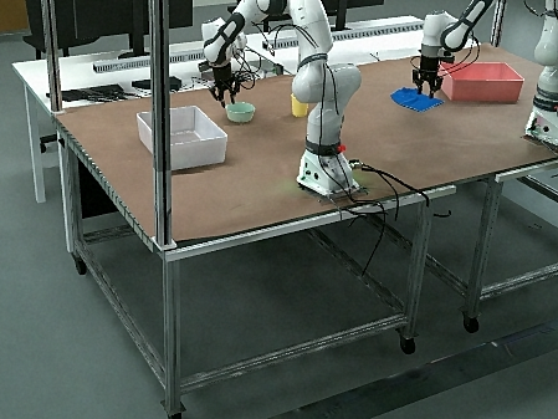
Query: What's the 3D distance point column 70, row 272 to the light green bowl located at column 237, row 110? A rough figure will do.
Result: 1.1 m
Query: What's the 3D distance point column 301, row 185 to point column 154, row 311? A rough figure will do.
Result: 1.0 m
Query: What's the 3D distance the blue cloth located at column 403, row 98 to point column 214, row 71? A rough figure will do.
Result: 0.9 m
Query: What's the 3D distance point column 361, row 377 to point column 261, row 202? A rough figure will do.
Result: 0.8 m
Query: From the camera's viewpoint, is the blue cloth located at column 403, row 98 closer in than point column 361, row 377? Write 1 for yes and 0 for no.
Result: 0
